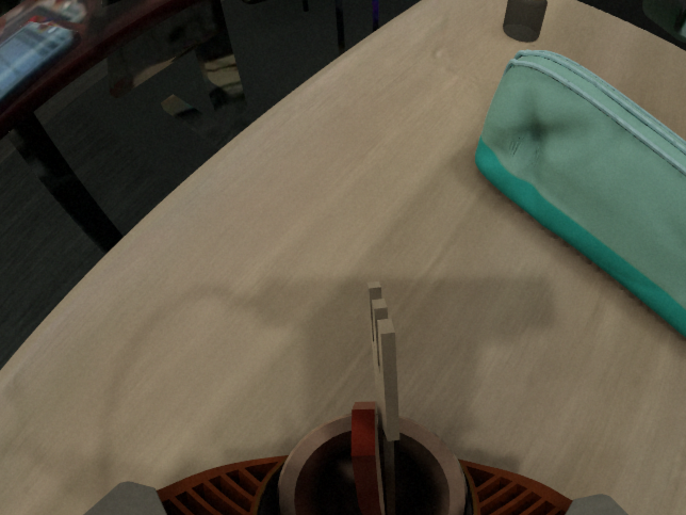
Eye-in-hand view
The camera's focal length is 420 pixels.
How far vertically does the small jar at (518, 20) sit from the gripper's forward line, in the gripper's own frame in cm? Round it.
up 29 centimetres
Looking at the gripper, is the teal pouch at (618, 174) off to its left or its right?
right
How big a vertical shift, in the end effector's frame, aims the gripper at the teal pouch at (618, 174) in cm? Round it.
up 12 centimetres
Sideways adjustment for the small jar at (518, 20) in cm? Round it.
right 13 centimetres
After going 2 centimetres forward, am I still short of the teal pouch at (618, 174)?
yes
At what distance from the camera does the small jar at (518, 20) appear in cm? Round it.
35 centimetres
